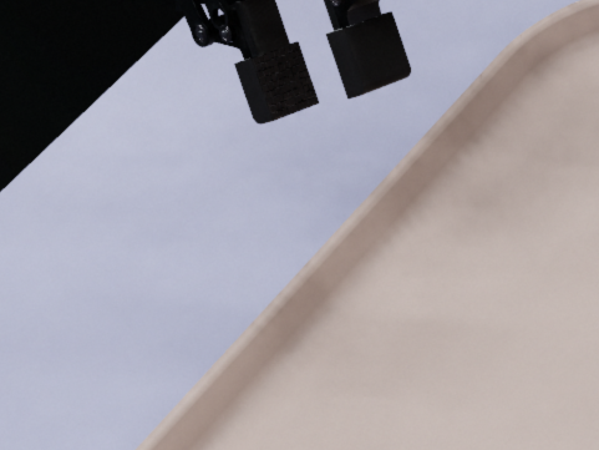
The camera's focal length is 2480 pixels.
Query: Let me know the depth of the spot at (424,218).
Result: 0.719 metres.
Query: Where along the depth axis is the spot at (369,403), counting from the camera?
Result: 0.654 metres, roughly.
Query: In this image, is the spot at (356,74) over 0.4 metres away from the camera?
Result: Yes
